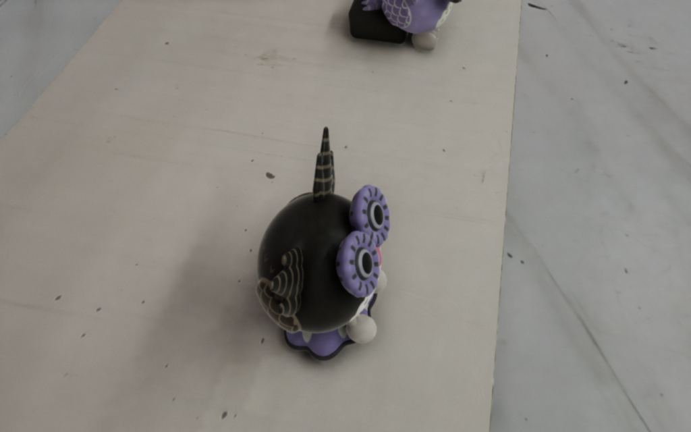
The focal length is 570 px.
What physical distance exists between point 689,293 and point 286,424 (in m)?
0.199

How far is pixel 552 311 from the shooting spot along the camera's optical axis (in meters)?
0.251

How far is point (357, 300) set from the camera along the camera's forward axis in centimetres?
14.1

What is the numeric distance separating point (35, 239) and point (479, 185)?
0.516ft

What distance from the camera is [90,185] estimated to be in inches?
8.31

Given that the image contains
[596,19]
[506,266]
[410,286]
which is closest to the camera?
[410,286]

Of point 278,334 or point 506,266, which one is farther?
point 506,266

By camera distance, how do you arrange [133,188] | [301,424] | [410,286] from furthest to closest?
1. [133,188]
2. [410,286]
3. [301,424]

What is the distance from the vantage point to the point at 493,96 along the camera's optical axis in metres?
0.240

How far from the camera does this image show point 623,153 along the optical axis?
31.0cm

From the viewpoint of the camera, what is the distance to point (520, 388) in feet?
0.752

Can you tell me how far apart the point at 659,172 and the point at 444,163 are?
6.06 inches

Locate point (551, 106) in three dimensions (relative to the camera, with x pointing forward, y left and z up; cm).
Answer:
(33.3, -12.0, 6.4)

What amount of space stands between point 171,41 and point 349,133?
10.4cm

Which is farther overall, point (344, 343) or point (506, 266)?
point (506, 266)

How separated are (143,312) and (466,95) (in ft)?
0.502

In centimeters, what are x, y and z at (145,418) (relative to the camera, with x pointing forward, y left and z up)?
(15.8, 5.5, -5.6)

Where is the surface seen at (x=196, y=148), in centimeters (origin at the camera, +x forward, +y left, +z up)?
(22.2, 5.8, 2.6)

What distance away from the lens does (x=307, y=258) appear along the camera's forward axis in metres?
0.135

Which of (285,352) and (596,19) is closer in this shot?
(285,352)

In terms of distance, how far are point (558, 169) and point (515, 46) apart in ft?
0.249

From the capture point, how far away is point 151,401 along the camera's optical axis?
16.1cm

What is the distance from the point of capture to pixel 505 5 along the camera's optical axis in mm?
282
